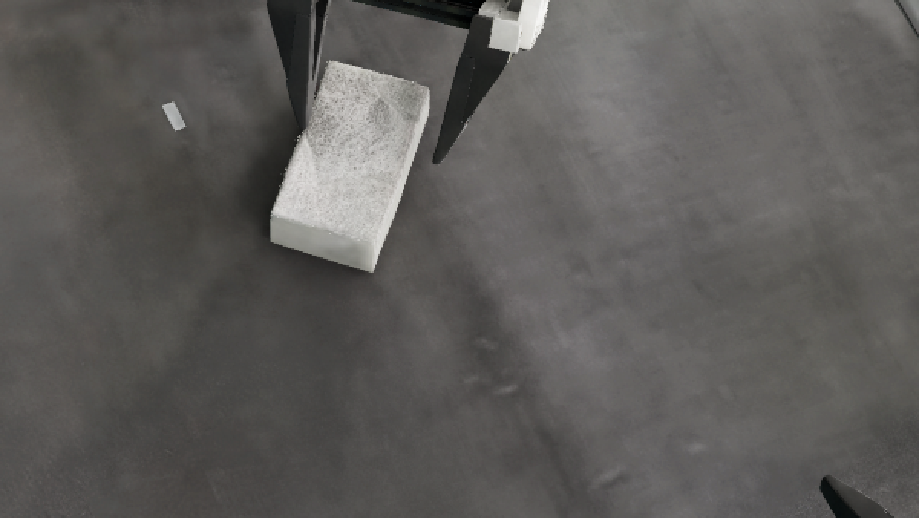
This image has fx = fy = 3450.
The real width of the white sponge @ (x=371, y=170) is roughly 0.06 m.
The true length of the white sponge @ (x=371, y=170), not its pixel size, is 0.11 m.
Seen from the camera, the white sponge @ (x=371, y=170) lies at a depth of 1.81 m.
